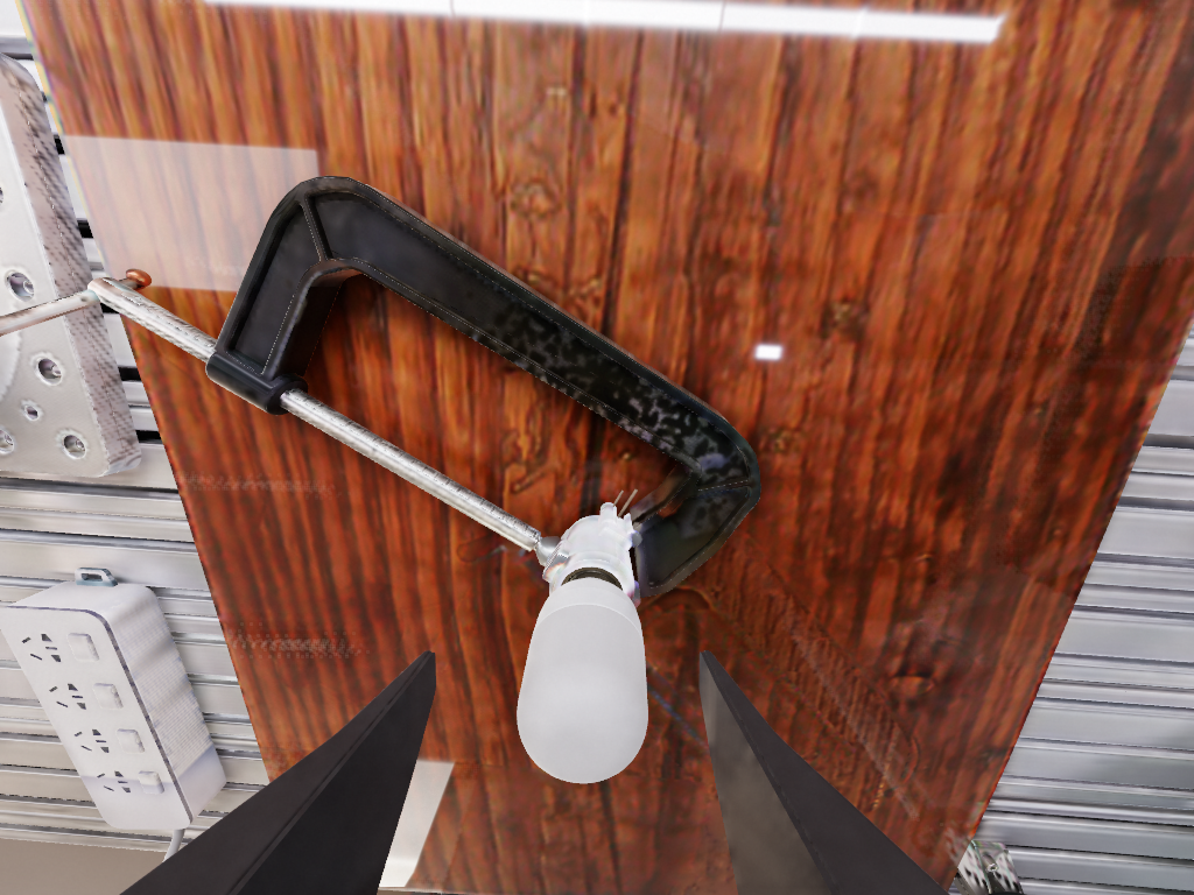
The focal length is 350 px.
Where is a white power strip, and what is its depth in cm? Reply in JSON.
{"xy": [96, 676], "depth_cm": 24.4}
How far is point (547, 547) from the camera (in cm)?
20.8
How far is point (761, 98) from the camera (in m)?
0.17
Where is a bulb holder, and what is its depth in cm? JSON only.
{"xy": [581, 547], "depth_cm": 18.4}
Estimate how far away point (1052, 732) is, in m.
0.27
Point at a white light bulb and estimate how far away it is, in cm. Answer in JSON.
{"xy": [591, 618], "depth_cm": 13.3}
